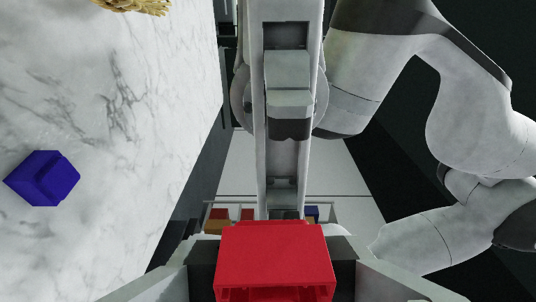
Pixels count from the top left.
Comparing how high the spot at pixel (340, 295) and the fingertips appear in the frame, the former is lower.
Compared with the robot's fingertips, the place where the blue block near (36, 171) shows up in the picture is higher.
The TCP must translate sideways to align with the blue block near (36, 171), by 16.7 cm to the left.
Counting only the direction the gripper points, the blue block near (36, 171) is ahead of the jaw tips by 8.9 cm.
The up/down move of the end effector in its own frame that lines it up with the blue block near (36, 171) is 1.1 cm up.
